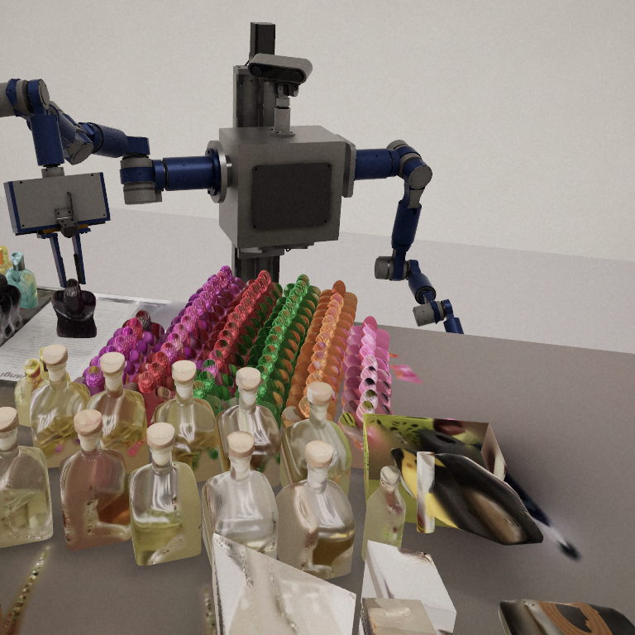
distance camera to the corked carafe at [83, 510]:
0.91 m
measured depth of the black bottle at [70, 316]:
1.32 m
nearest pick (the spot at [113, 154], the spot at [364, 612]):
the spot at [364, 612]
range the black bottle at [70, 316] to the corked carafe at [83, 510]:
0.49 m
Euclidean distance the spot at [398, 228] to the spot at [112, 327]:
0.95 m
